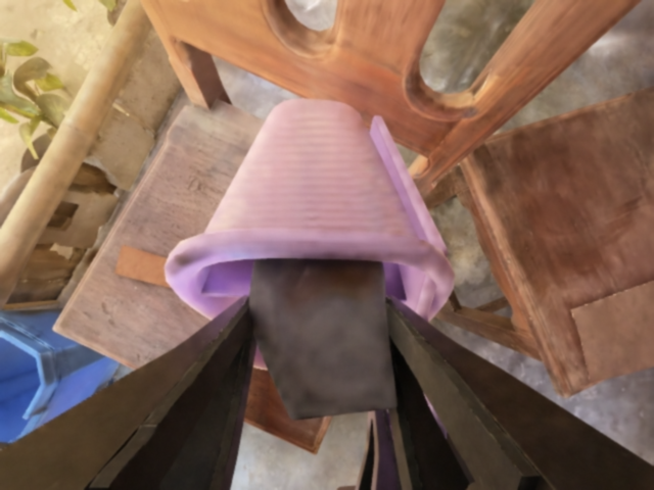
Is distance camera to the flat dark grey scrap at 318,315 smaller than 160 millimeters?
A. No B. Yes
B
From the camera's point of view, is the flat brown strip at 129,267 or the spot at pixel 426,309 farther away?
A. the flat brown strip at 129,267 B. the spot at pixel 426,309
A
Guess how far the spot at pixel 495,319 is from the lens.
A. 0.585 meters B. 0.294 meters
A
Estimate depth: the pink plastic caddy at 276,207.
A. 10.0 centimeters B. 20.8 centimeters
A
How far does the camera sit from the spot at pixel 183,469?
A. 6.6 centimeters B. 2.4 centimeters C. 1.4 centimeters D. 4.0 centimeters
A
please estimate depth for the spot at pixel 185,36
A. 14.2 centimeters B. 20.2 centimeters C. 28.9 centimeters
C
